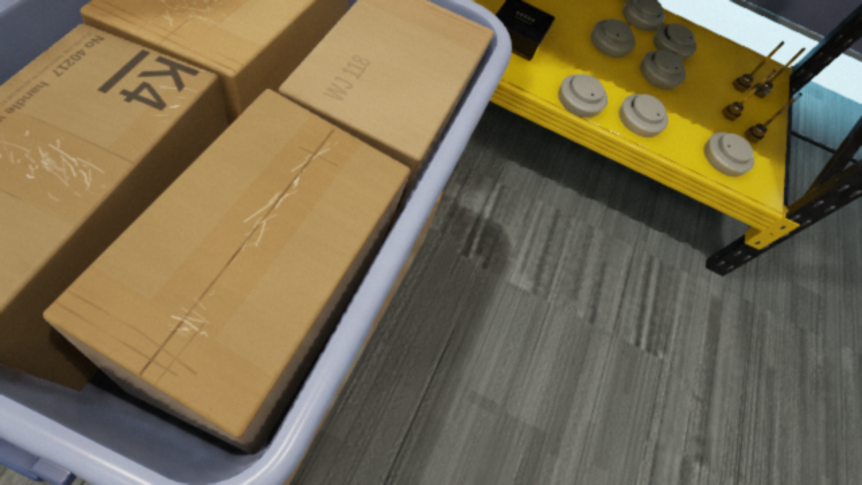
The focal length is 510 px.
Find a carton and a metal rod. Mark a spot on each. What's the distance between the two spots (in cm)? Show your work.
Carton: at (163, 309), depth ≈ 34.9 cm
Metal rod: at (752, 136), depth ≈ 105.7 cm
Difference across the image ≈ 88.6 cm
Depth difference = 105.7 - 34.9 = 70.8 cm
Total distance = sqrt(difference across the image^2 + depth difference^2) = sqrt(88.6^2 + 70.8^2) = 113.4 cm
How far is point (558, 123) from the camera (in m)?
1.01
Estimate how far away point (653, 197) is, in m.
1.24
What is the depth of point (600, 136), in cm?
99.8
